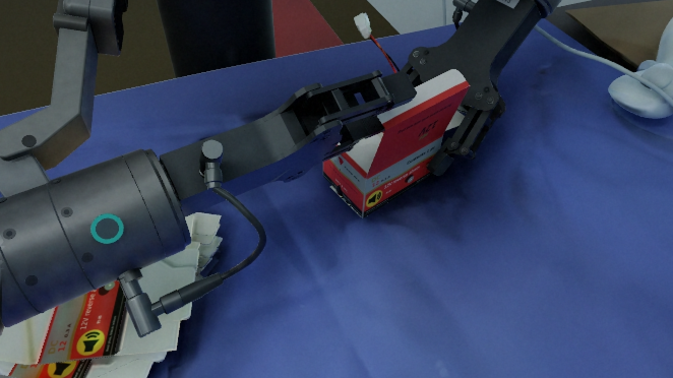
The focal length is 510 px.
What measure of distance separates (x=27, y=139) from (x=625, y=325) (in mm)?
369

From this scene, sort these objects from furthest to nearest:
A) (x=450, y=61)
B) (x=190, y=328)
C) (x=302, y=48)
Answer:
(x=302, y=48) > (x=450, y=61) > (x=190, y=328)

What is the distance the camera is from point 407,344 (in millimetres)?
326

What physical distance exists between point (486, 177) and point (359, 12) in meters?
1.849

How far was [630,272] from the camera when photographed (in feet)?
1.204

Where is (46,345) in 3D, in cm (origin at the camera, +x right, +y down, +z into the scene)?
(-17.3, 9.4, 30.3)

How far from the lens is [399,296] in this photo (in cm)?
35.0

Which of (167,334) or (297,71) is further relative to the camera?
(297,71)

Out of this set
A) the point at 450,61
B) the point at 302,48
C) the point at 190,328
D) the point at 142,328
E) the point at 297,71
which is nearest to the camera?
the point at 142,328

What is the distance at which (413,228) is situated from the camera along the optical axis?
390 mm

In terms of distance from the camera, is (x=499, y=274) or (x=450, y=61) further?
(x=450, y=61)

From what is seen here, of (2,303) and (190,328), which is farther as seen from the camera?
(190,328)

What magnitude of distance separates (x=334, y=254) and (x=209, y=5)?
1.014 ft

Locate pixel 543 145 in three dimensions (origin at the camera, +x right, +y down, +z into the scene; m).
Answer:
(0.188, -0.039, 0.458)

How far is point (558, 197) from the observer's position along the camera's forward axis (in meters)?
0.415

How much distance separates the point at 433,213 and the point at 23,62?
75.71 inches

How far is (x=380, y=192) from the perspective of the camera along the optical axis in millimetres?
386

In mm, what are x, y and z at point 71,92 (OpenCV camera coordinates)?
(-128, -47, 244)

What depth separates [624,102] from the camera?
46.4 centimetres

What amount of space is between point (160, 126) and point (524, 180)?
1.076 feet

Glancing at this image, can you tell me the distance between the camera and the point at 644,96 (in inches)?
17.66

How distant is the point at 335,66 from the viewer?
54.0 cm

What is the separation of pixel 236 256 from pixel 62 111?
0.164 m
